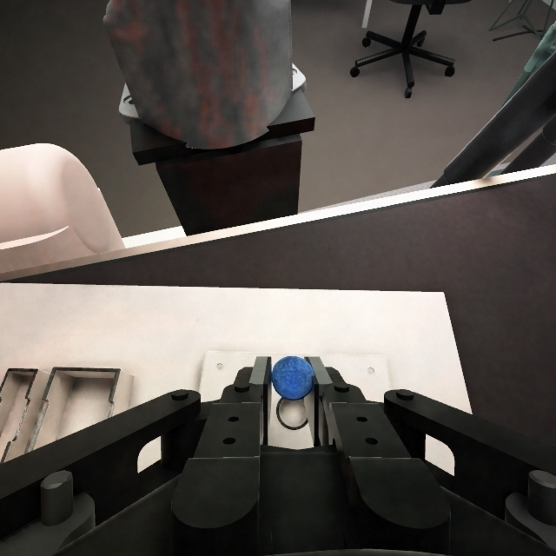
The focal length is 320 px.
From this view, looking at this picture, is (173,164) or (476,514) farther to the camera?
(173,164)

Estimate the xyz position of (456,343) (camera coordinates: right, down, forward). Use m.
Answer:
(0.118, 0.043, 0.213)

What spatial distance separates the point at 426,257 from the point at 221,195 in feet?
0.698

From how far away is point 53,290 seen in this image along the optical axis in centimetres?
22.9

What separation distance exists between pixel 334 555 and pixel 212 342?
7.86 inches

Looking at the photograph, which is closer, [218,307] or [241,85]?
[218,307]

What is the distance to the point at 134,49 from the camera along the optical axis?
0.805 ft

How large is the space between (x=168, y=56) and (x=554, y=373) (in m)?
0.343

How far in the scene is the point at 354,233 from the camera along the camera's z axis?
0.840 ft

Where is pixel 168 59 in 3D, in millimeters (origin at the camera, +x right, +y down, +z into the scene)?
(-82, -163, 240)

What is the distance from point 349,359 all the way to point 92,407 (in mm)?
156

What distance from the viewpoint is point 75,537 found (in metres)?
0.058

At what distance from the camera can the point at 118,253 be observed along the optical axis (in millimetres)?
252

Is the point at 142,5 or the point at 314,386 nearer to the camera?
the point at 314,386

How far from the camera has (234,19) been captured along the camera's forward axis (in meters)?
0.226

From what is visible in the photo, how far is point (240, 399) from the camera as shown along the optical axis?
9.6cm

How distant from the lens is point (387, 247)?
25.0 centimetres
